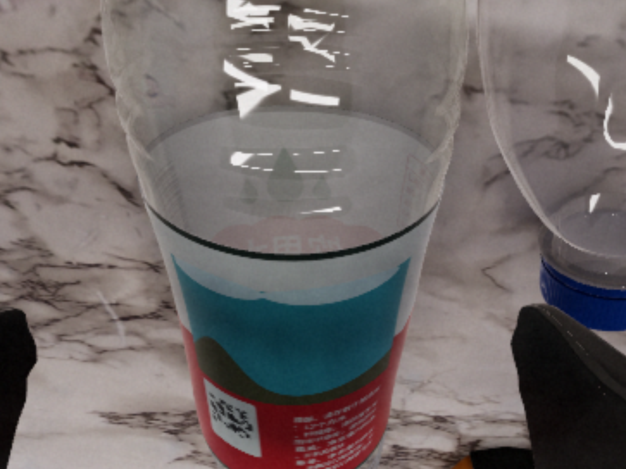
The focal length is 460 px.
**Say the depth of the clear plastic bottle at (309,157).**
6.6 cm

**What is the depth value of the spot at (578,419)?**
6.5 cm

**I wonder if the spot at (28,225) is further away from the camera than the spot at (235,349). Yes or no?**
yes

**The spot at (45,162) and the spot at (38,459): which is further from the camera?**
the spot at (38,459)

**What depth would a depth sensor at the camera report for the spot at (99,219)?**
15.1 cm

